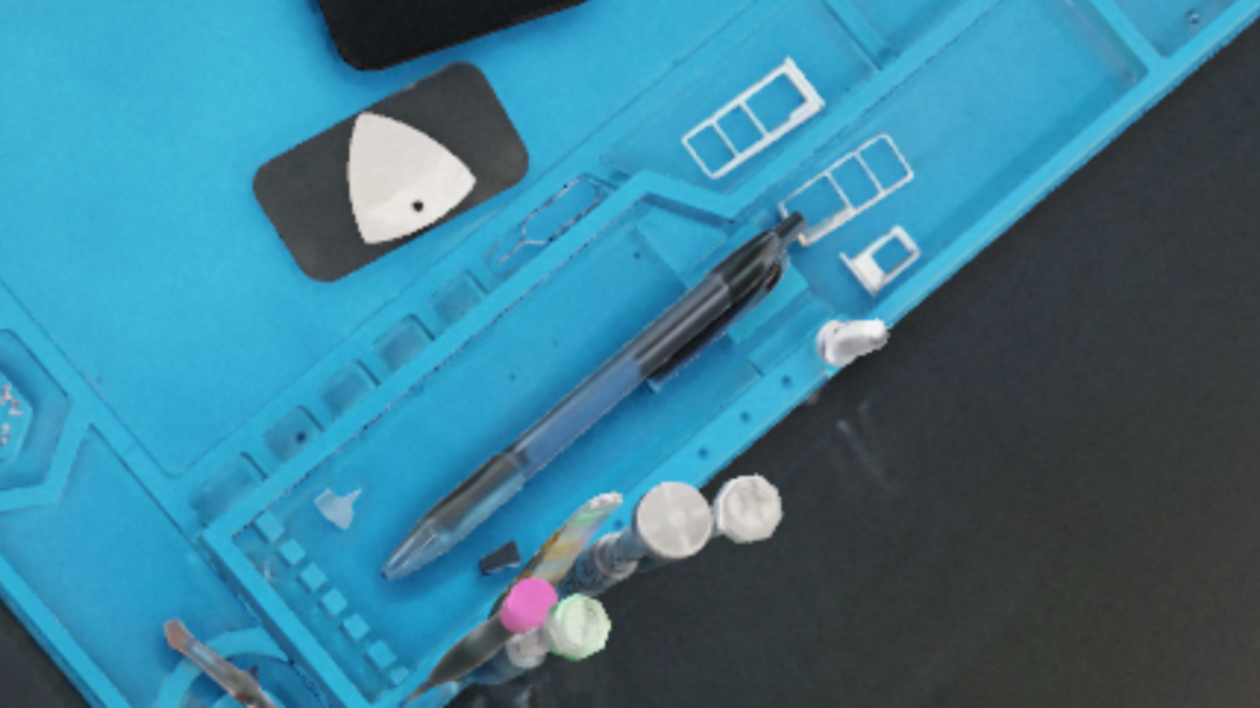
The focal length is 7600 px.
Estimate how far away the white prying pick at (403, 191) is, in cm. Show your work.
Physical span ≈ 2.8 cm
Endpoints: (352, 141), (431, 219)
Span in pixels = √((431 − 352)² + (219 − 141)²) = 111 px
Distance = focal length × physical span / span in pixels = 7600 × 2.8 / 111 = 191.7 cm
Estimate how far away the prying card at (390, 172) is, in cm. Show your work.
Physical span ≈ 7.0 cm
Endpoints: (276, 235), (505, 111)
Span in pixels = √((505 − 276)² + (235 − 111)²) = 260 px
Distance = focal length × physical span / span in pixels = 7600 × 7.0 / 260 = 204.6 cm
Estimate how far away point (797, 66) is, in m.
1.971
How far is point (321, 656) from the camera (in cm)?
188.1
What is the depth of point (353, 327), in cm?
191.7
